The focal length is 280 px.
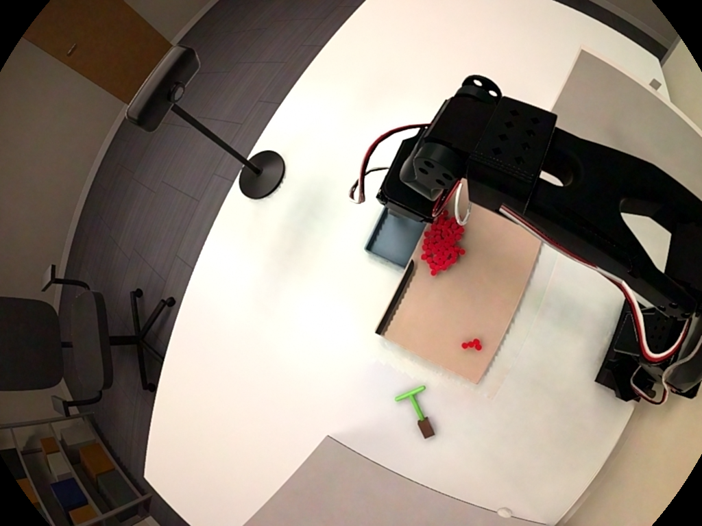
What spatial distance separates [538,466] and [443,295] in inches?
9.49

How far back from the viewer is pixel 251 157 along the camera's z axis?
1.135ft

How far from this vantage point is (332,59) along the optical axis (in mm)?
349

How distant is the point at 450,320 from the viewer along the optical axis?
0.790 ft

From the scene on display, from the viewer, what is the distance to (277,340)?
11.87 inches

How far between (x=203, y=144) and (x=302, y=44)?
2.939 feet

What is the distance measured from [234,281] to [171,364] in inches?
7.31

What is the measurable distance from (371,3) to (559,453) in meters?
0.754

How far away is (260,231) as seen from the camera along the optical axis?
1.080ft

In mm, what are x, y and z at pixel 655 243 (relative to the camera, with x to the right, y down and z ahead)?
(383, -25, 193)

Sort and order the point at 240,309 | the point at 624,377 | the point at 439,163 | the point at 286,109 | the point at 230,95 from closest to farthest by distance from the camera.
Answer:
the point at 439,163 < the point at 624,377 < the point at 240,309 < the point at 286,109 < the point at 230,95

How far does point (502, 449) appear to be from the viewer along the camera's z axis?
21.7 cm

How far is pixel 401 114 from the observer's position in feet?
0.997

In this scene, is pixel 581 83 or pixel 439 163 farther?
pixel 581 83

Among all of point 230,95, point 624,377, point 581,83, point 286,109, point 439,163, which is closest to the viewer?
point 439,163

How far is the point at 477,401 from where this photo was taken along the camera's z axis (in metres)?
0.236

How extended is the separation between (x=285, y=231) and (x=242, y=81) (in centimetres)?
172.4

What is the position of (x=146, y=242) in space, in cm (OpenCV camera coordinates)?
(-132.1, -13.1, 143.5)

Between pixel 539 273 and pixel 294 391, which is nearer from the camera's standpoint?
pixel 539 273

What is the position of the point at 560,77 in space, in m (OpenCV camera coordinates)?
(0.303, -0.269, 0.252)

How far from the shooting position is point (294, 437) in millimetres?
279

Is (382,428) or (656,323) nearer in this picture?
(656,323)

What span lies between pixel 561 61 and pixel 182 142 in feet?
6.491
